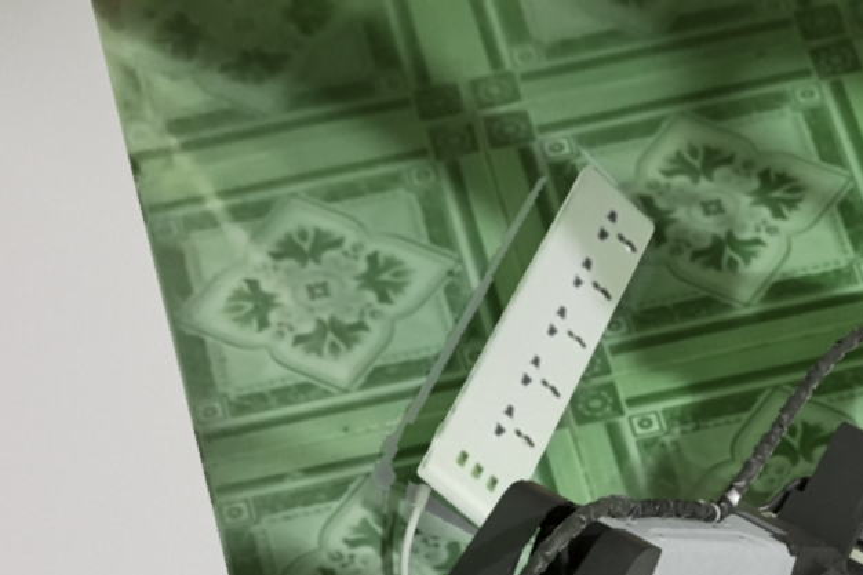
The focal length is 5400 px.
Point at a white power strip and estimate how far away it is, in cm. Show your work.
Location: (570, 273)
Edges: (497, 324), (583, 371)
Apparent span = √((583 - 497)² + (371 - 324)²) = 98 px
True span ≈ 7.2 cm
Distance from the camera = focal length · true span / apparent span = 5400 · 7.2 / 98 = 396.7 cm
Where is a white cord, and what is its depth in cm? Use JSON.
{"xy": [408, 534], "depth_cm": 382.6}
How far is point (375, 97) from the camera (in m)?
4.181
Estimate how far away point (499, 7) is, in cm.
424.3
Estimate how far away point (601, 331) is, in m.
3.960
